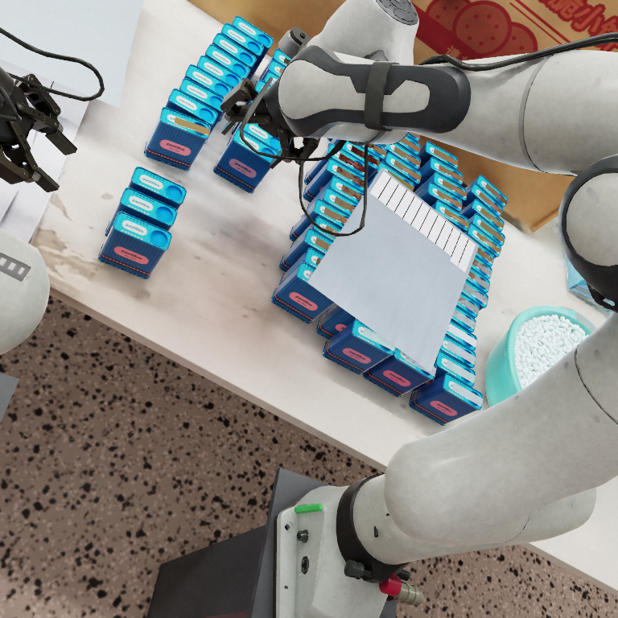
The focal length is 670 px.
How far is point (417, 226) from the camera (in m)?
1.229
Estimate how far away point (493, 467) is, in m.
0.617
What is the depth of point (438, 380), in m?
1.119
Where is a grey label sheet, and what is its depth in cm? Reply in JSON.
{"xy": [425, 269], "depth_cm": 119.0}
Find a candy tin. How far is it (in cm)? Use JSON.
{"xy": [181, 142], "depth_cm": 108.5}
